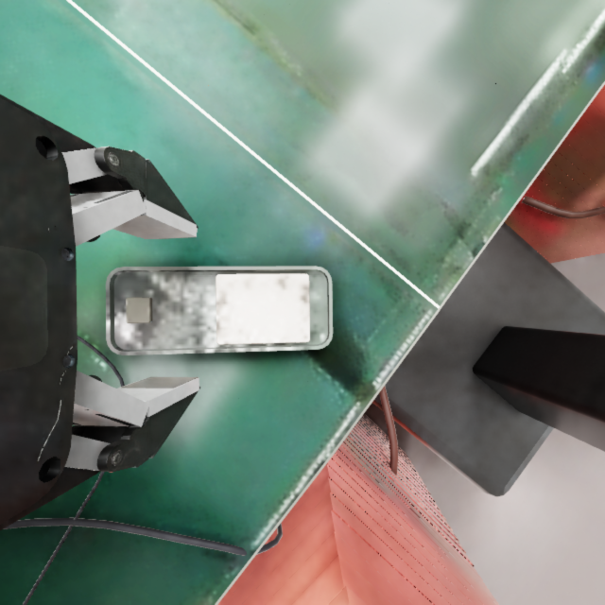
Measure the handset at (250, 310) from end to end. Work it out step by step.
Real span ≈ 12.2 cm
Opposite edges: (105, 311), (332, 310)
Span in pixels = √((332 - 105)² + (311 - 310)²) = 227 px
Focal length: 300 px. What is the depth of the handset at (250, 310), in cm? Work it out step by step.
Distance = focal length × real span / span in pixels = 300 × 12.2 / 227 = 16.1 cm
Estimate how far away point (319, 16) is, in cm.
18.6
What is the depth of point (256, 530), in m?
0.178
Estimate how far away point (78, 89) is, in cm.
17.2
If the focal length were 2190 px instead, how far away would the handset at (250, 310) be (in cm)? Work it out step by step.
Distance = focal length × real span / span in pixels = 2190 × 12.2 / 227 = 117.7 cm
